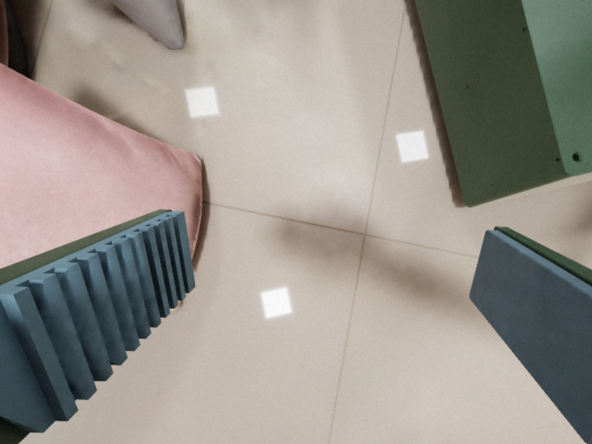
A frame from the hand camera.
Are my fingertips within 70 cm of pixel (103, 173)? True or false?
=> true
